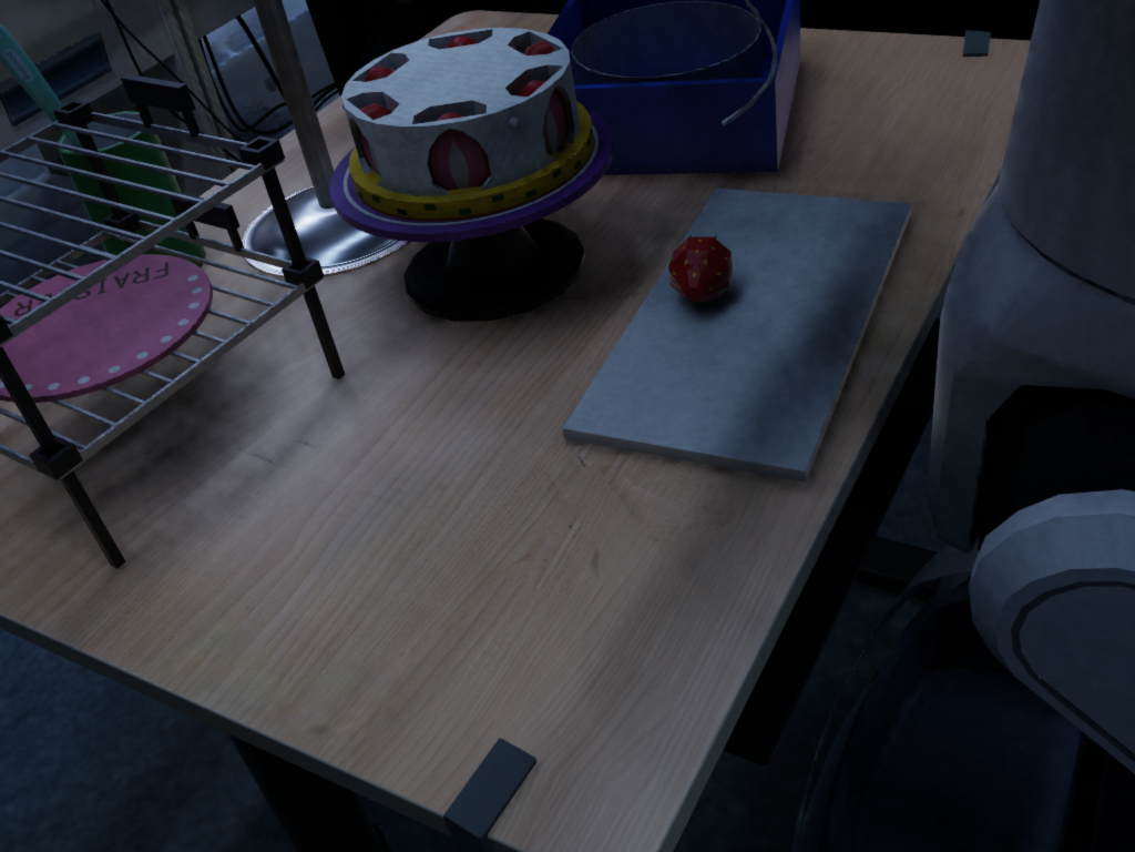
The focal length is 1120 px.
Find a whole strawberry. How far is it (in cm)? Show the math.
Position in the image: (705, 264)
Opposite edges: (669, 268), (732, 268)
Apparent size = 732 - 669 = 63 px
True size ≈ 3.9 cm
Distance = focal length · true size / apparent size = 1120 · 3.9 / 63 = 69.3 cm
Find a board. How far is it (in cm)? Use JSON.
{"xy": [773, 358], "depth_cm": 64.0}
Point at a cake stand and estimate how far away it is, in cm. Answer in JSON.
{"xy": [545, 263], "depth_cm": 75.3}
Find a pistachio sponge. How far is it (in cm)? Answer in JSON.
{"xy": [461, 204], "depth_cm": 65.4}
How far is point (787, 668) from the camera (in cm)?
55.9
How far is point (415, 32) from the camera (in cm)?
200.7
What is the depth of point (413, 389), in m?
0.682
